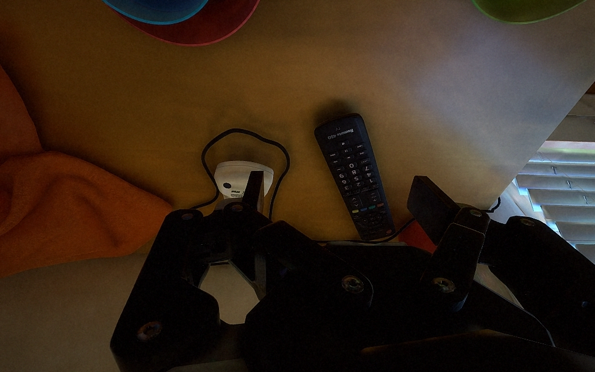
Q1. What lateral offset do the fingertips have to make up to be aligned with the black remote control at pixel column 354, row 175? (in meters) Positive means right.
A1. 0.048

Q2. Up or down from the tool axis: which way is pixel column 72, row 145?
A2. down

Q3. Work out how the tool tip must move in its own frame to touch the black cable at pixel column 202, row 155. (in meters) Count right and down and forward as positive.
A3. [-0.116, 0.027, 0.115]

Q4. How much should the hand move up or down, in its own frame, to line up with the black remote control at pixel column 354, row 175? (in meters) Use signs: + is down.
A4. 0.061

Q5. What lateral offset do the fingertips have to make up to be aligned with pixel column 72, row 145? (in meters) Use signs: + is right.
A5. -0.267

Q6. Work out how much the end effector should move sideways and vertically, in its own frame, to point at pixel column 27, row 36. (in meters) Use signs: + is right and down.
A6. [-0.244, -0.080]

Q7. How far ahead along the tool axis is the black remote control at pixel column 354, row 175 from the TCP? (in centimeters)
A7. 13.2

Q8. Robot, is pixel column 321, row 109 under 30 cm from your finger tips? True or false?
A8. true

